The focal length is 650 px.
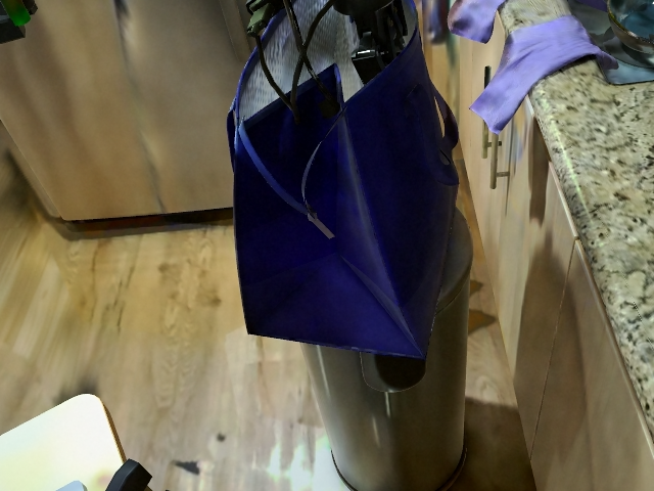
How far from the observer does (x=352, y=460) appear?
1251mm

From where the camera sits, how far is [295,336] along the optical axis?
86.7 cm

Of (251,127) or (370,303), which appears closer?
(251,127)

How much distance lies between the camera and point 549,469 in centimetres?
110.3

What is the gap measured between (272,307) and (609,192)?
432 mm

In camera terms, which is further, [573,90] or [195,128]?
[195,128]

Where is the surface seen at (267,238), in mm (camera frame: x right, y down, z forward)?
(-69, -8, 758)

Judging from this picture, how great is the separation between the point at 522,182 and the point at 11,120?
1.36 meters

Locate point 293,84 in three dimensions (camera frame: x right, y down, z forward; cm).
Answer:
(-3.1, -14.9, 60.2)

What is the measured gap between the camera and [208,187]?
1.90 m

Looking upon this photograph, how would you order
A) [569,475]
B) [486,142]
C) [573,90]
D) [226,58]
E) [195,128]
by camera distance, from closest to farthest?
[573,90], [569,475], [486,142], [226,58], [195,128]

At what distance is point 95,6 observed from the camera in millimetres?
1491

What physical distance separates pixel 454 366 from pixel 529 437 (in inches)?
12.85

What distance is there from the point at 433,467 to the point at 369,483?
5.28 inches

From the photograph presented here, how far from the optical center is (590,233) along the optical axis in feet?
2.18

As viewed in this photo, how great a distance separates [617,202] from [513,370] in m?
0.76

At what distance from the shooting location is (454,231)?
96.2cm

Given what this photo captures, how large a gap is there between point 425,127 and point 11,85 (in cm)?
137.8

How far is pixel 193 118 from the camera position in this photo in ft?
5.64

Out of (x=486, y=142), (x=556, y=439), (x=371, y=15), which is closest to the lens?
(x=371, y=15)

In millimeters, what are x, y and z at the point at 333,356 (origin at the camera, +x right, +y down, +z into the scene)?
(10, 163, 960)

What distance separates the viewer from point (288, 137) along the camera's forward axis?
68.0 cm

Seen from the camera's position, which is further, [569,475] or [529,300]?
[529,300]
